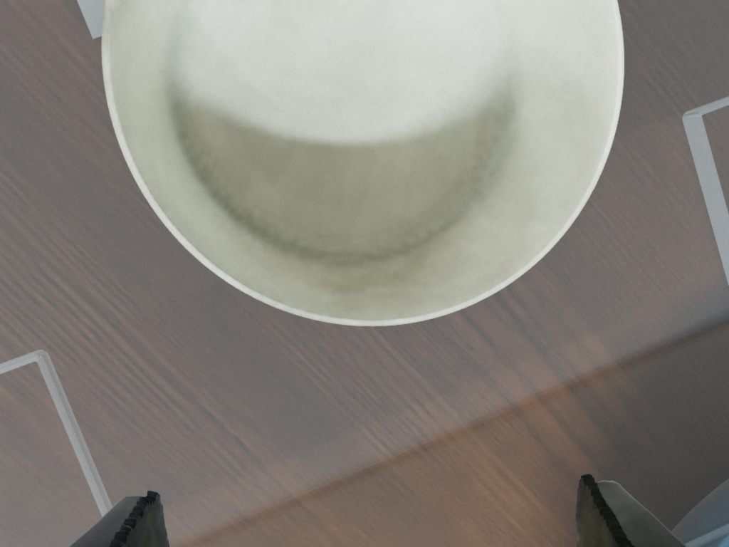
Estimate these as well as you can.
Given the spot at pixel (468,298) and the spot at pixel (516,49), the closer one to the gripper is the spot at pixel (468,298).
The lateral offset of the spot at pixel (453,221) from the gripper fingertips is 2.7 centimeters to the right.
The forward offset of the spot at pixel (453,221) from the gripper's fingertips along the gripper's pointing direction is 13.7 centimeters.
